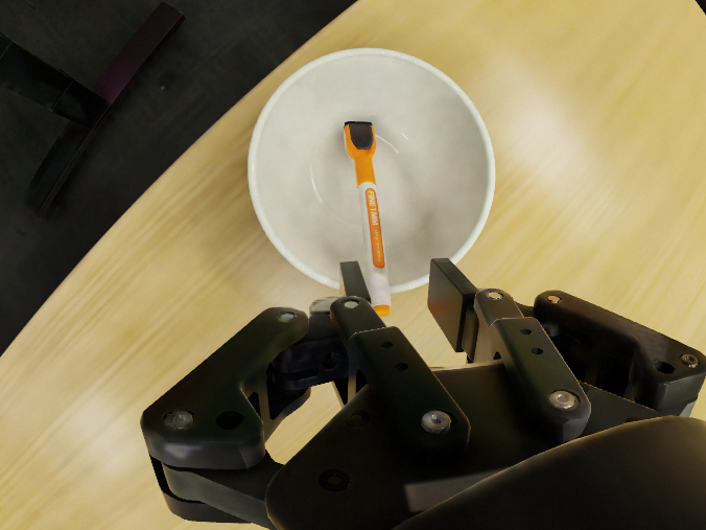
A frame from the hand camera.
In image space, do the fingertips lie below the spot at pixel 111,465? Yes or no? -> No
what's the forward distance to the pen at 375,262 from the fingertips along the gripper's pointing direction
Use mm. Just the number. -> 40
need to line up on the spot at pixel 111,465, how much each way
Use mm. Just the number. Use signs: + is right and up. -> -182, -184
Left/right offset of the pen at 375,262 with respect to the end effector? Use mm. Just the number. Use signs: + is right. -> -1
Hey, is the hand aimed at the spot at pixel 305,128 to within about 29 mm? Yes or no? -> No
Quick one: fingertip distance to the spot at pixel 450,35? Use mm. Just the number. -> 204
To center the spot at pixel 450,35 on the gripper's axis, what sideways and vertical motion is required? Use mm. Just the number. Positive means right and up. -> 69, 121
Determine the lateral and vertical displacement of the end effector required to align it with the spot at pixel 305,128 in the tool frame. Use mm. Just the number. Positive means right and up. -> -34, 53
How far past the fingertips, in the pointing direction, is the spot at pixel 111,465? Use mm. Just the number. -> 62
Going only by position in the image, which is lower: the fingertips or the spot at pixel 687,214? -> The fingertips
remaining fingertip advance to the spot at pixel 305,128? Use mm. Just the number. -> 110
